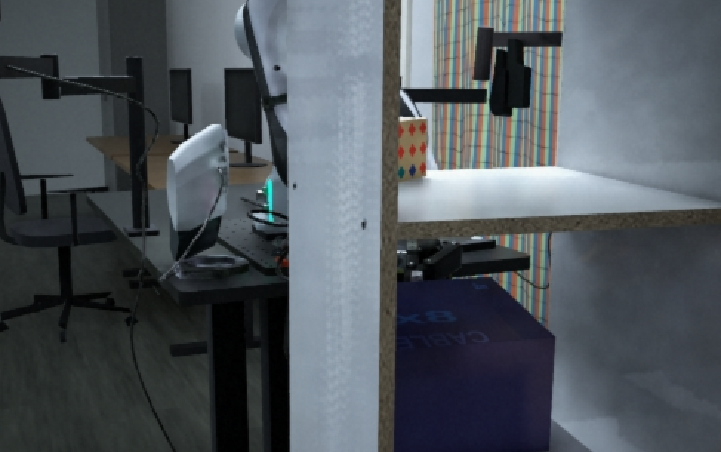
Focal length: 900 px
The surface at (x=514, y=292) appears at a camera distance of 256 centimetres.
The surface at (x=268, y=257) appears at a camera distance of 146 centimetres.
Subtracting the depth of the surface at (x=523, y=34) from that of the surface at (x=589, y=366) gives -79 centimetres.
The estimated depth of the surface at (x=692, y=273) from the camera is 78 centimetres.
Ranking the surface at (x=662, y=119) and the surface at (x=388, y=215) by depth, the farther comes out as the surface at (x=662, y=119).
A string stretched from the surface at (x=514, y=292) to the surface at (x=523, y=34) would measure 100 centimetres.
